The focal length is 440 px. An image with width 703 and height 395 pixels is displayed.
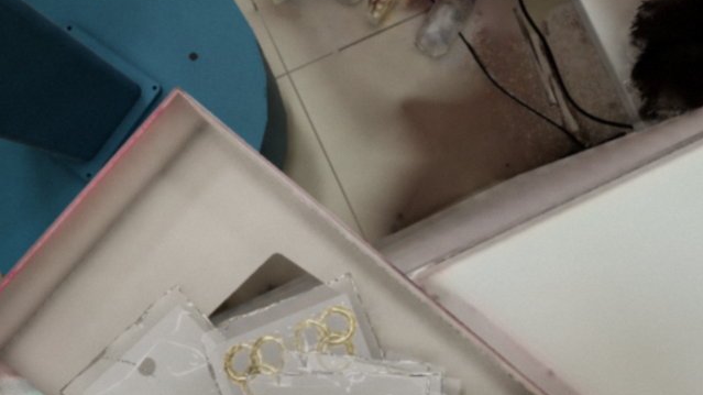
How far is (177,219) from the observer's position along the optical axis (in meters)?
0.171

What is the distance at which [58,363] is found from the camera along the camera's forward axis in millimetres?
166

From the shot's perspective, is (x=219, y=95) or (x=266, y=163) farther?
(x=219, y=95)

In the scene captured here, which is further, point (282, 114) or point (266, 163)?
point (282, 114)

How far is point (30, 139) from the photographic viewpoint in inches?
20.69

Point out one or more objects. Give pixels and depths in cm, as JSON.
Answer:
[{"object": "small bottle", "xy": [440, 35], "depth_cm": 91.2}, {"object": "shallow open box", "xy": [188, 167], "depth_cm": 17.3}]

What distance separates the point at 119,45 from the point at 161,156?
630mm

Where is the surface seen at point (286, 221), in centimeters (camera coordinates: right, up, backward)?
(-2.5, -1.0, -17.2)

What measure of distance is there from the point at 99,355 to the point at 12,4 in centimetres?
40.7

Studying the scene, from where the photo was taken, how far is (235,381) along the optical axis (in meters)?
0.159

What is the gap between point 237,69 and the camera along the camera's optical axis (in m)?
0.682

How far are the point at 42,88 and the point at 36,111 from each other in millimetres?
31

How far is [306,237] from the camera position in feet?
0.562

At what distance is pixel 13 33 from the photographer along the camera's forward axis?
42.8 cm

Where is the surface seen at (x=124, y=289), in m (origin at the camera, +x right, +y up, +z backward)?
(-0.087, -0.035, -0.169)

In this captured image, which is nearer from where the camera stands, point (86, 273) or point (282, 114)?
point (86, 273)

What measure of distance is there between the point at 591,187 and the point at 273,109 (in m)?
0.587

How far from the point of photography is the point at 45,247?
0.476 ft
